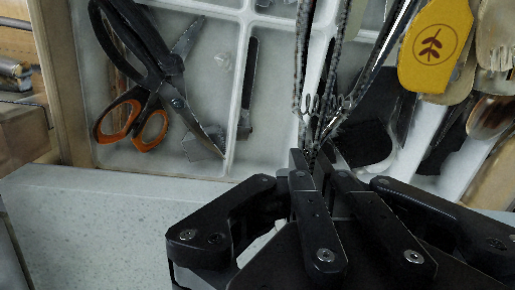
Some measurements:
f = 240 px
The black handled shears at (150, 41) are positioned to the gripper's left.
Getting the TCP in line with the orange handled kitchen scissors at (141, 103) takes one hundred eighty-eight millimetres left and seven millimetres up.
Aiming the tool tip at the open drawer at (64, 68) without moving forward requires two hundred forty-six millimetres left and fifty-three millimetres up.
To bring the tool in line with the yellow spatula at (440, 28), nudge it right.
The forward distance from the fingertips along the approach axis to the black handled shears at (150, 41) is one hundred thirty-six millimetres.
